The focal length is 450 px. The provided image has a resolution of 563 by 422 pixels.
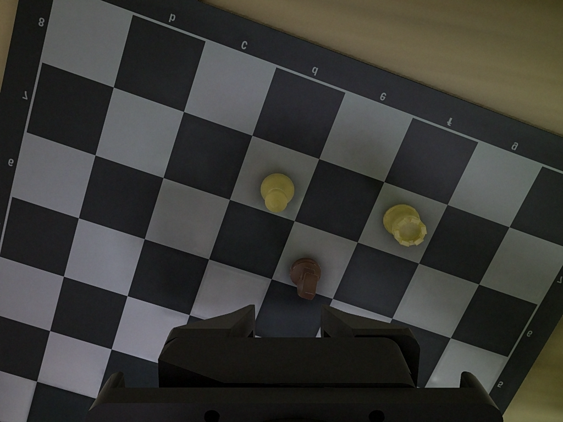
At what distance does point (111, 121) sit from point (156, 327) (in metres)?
0.119

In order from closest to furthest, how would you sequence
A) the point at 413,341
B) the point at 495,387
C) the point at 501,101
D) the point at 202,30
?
the point at 413,341
the point at 202,30
the point at 501,101
the point at 495,387

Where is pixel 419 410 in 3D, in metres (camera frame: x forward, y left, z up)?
(0.110, -0.033, -0.048)

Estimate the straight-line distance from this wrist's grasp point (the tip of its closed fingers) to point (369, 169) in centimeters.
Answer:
8.7

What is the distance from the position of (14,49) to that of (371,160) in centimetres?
18.7

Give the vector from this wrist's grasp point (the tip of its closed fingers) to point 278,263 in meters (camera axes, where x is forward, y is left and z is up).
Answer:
(0.037, 0.005, 0.021)

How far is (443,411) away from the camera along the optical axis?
110 millimetres

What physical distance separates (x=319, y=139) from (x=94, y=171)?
0.120 m

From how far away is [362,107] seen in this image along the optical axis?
230mm

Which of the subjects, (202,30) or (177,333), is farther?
(202,30)

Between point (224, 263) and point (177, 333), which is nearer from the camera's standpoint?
point (177, 333)

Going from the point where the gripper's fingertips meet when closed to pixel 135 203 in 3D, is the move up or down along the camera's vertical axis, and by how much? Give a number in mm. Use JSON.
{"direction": "up", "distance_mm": 55}

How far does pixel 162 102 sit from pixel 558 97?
0.213 m

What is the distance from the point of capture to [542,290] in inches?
10.07

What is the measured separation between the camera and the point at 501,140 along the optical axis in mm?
234

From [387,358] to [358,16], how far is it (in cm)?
18.2

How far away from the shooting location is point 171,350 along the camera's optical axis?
13.0 cm

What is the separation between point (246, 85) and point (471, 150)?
0.121m

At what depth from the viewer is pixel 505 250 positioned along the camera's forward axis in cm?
25.0

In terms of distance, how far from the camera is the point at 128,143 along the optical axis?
9.30 inches

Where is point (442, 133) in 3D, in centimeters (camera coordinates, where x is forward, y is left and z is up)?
(23.3, -8.3, 4.0)

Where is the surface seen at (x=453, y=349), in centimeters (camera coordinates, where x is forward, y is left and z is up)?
(26.6, -10.1, -8.1)

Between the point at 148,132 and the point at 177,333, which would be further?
the point at 148,132

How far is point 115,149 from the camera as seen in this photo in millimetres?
237

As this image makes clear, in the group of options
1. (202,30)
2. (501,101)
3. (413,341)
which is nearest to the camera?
(413,341)

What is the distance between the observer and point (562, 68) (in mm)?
244

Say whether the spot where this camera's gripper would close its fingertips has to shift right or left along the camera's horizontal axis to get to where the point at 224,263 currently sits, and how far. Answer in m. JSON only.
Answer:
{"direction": "left", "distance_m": 0.035}
